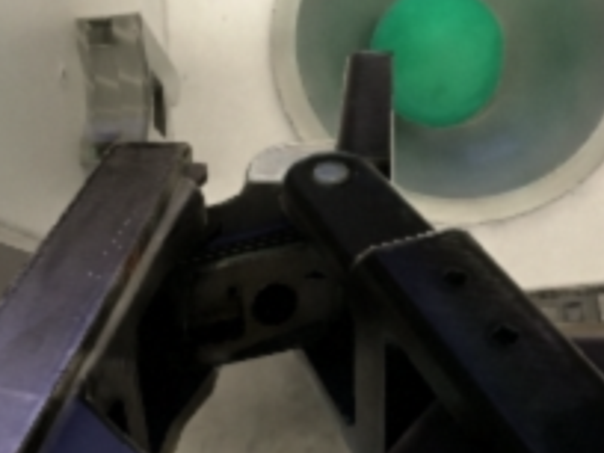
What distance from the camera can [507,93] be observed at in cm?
48.9

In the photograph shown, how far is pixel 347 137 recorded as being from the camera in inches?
5.20

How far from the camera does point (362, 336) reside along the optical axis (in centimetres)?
10.4

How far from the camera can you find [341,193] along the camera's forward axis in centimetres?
11.6

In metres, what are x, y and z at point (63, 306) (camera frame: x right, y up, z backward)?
(-0.021, -0.007, -0.094)

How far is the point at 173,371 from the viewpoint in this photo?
124 mm

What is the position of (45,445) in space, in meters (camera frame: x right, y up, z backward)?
(-0.020, -0.017, -0.083)

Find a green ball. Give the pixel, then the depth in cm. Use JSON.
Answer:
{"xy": [433, 39], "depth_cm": 43.7}

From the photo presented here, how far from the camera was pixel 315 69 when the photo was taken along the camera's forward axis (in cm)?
46.1

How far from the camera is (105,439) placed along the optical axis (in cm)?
8.4

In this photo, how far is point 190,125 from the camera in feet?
1.437
